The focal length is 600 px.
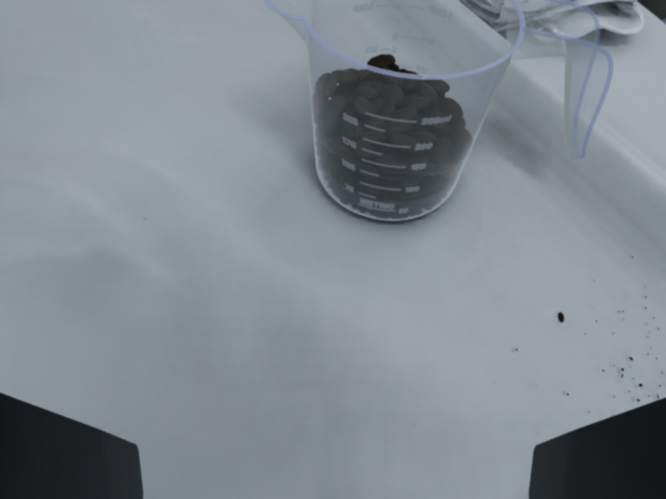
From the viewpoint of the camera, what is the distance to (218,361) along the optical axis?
22.3 centimetres

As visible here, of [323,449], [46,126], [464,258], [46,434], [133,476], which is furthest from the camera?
[46,126]

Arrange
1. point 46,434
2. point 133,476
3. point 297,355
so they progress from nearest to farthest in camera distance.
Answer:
point 46,434 < point 133,476 < point 297,355

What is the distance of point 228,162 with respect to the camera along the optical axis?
0.943 feet

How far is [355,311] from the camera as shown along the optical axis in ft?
0.786

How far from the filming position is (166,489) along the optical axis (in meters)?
0.195

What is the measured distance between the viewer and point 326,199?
27.6 cm

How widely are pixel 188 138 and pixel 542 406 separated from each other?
7.97 inches

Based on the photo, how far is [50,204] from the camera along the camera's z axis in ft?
0.873

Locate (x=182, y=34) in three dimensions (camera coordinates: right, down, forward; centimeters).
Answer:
(-8.8, -12.7, 35.0)

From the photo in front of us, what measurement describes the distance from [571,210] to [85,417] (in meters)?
0.225

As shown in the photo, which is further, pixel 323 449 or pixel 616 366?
pixel 616 366

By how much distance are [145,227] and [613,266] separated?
205mm

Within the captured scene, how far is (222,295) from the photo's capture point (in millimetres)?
241

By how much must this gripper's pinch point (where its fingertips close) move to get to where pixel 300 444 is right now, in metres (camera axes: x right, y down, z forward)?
(-0.012, 0.028, 0.099)

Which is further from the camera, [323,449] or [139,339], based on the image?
[139,339]

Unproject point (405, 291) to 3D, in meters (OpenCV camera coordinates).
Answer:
(0.030, 0.017, 0.247)

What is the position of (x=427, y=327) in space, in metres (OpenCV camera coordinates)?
(0.038, 0.031, 0.237)

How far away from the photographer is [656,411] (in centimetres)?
6.7

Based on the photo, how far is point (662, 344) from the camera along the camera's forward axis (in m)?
0.237

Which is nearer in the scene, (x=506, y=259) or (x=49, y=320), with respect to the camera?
(x=49, y=320)

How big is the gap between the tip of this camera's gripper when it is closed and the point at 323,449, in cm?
10.3

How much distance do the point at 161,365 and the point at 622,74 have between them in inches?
12.17

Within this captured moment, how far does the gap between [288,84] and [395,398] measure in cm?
18.7

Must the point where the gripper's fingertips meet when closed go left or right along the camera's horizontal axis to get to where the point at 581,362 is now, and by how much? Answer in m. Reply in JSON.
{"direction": "right", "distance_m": 0.096}

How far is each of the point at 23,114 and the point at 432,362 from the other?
0.773ft

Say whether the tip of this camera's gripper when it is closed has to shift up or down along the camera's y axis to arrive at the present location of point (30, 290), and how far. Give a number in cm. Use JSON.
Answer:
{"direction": "up", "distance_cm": 2.3}
